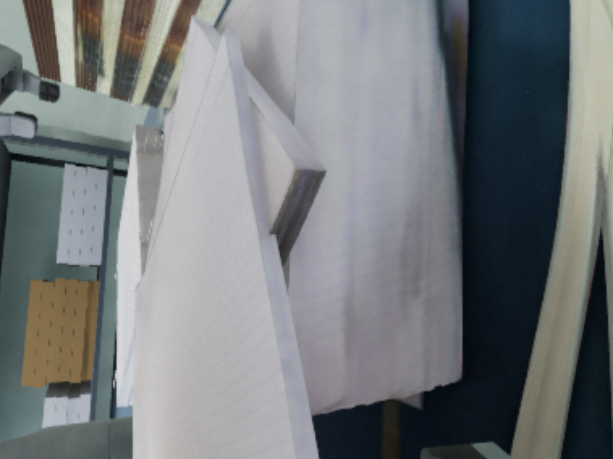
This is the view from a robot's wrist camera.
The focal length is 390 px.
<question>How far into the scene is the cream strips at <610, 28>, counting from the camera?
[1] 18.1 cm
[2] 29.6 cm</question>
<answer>[1] 18.1 cm</answer>
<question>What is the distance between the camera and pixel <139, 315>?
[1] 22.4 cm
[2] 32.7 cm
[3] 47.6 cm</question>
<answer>[3] 47.6 cm</answer>
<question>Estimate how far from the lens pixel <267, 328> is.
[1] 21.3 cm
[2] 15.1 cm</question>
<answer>[2] 15.1 cm</answer>
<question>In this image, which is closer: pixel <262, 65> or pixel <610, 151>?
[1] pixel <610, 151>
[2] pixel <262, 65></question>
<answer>[1] pixel <610, 151></answer>
